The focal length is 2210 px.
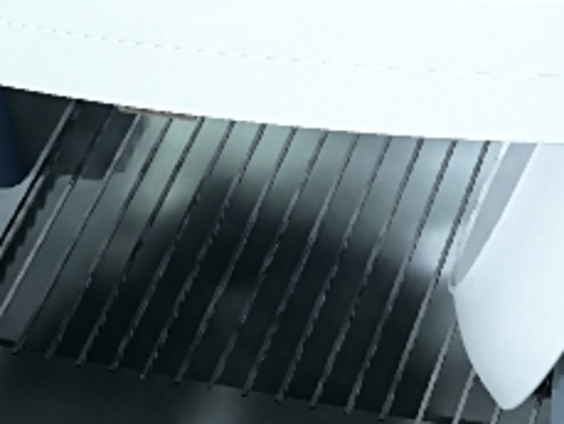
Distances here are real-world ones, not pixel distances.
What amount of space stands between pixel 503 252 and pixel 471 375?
0.124 metres

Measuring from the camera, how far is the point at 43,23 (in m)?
0.741

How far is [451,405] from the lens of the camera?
3.554 feet

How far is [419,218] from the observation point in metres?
1.176

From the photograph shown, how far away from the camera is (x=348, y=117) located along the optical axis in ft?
2.373

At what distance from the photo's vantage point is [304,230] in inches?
46.46

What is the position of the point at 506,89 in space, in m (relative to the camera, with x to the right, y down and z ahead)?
(0.071, -0.039, 0.703)

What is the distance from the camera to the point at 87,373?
109.0 cm

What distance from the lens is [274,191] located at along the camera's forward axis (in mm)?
1204

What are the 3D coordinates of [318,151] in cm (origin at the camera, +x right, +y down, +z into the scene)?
(2.0, -3.2, 118.0)

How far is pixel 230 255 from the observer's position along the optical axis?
1174 millimetres

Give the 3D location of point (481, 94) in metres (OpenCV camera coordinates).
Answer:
(0.064, -0.037, 0.706)

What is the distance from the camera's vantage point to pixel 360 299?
114.0cm
